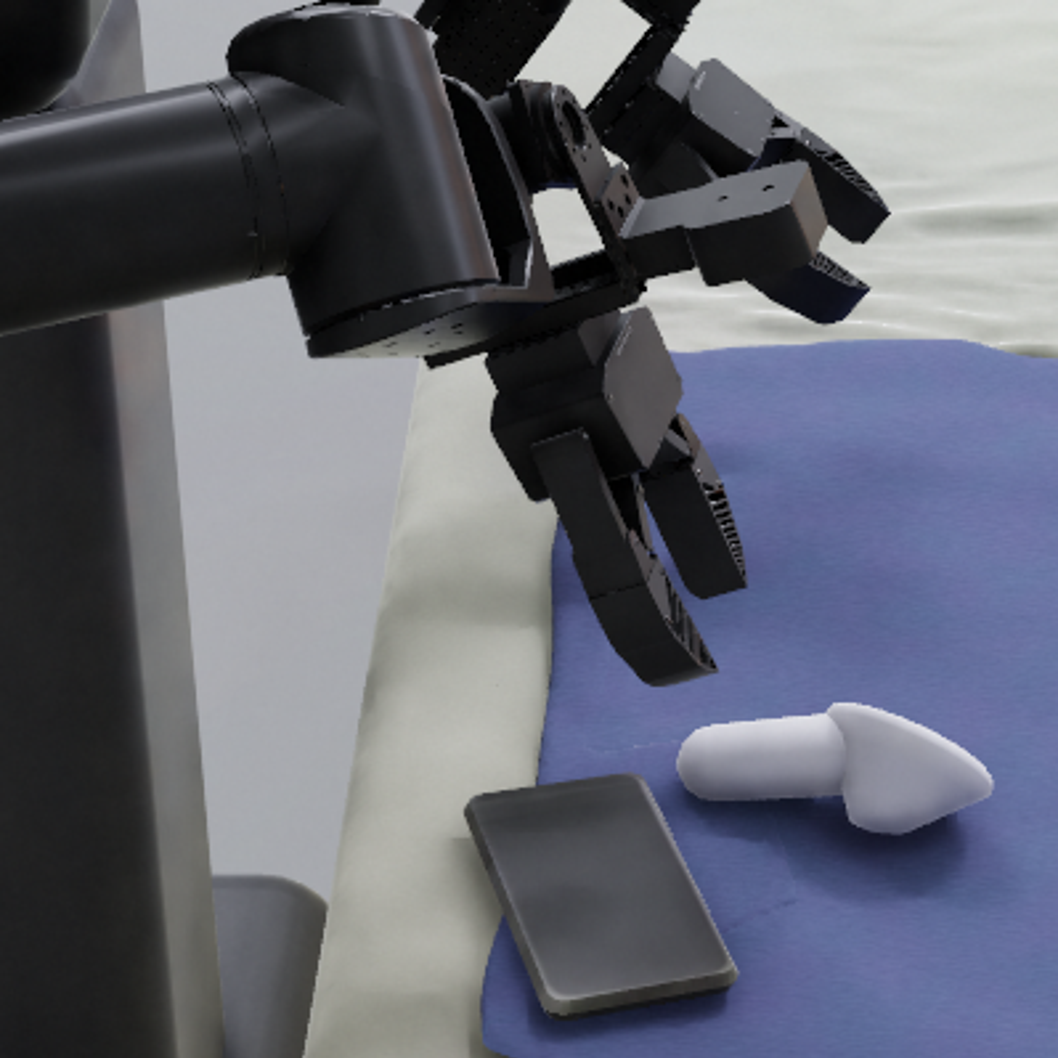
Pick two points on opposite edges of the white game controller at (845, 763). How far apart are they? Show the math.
Physical size: about 13.5 cm
Edge pixels: (692, 734), (991, 792)
Size in pixels = sqrt((991 - 692)^2 + (792 - 734)^2) = 305 px
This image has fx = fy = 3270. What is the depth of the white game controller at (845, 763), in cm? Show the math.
Distance from the camera = focal length * physical size / size in pixels = 3270 * 13.5 / 305 = 144.7 cm
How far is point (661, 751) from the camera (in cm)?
147.5
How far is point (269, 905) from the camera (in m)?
1.768
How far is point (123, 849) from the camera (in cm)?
142.8
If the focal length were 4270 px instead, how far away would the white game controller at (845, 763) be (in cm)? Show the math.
Distance from the camera = focal length * physical size / size in pixels = 4270 * 13.5 / 305 = 189.0 cm
